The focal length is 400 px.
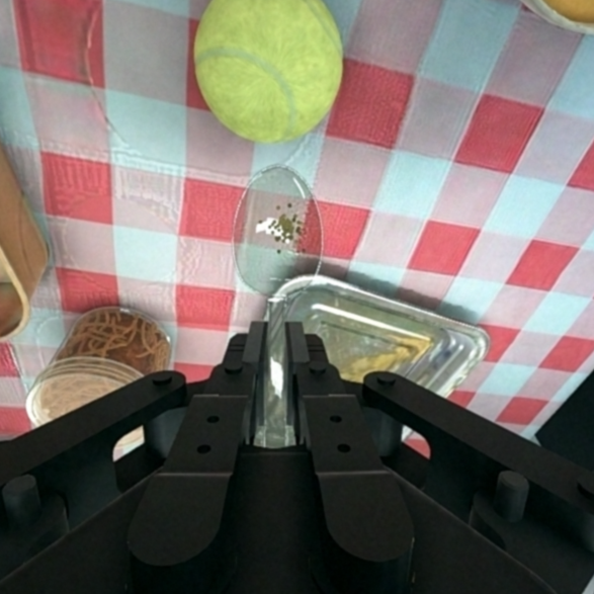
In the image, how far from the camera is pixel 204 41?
157 millimetres

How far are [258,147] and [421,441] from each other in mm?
348

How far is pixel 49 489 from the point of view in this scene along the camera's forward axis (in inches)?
3.04

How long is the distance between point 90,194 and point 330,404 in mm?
225

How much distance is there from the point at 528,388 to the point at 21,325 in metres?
0.418

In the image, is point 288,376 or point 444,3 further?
point 444,3

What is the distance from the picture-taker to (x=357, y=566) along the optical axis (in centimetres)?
5.1

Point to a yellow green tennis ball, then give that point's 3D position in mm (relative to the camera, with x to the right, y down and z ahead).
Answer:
(245,60), at (-20, -91, 151)

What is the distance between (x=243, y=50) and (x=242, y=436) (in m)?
0.140

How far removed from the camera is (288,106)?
0.163 meters

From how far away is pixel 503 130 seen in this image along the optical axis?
0.236 meters

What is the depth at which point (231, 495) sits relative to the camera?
6.6 centimetres

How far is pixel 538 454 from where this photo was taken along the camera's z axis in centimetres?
8.1

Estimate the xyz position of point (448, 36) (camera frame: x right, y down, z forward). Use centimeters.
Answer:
(7.9, -13.6, 20.5)

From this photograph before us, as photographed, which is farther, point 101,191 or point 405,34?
point 101,191

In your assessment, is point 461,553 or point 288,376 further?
point 288,376

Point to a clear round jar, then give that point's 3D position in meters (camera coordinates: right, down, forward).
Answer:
(96, 339), at (-0.134, 0.028, 0.267)

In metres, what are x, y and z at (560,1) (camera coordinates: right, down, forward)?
(0.107, -0.121, 0.160)

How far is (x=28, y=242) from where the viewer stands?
0.787ft
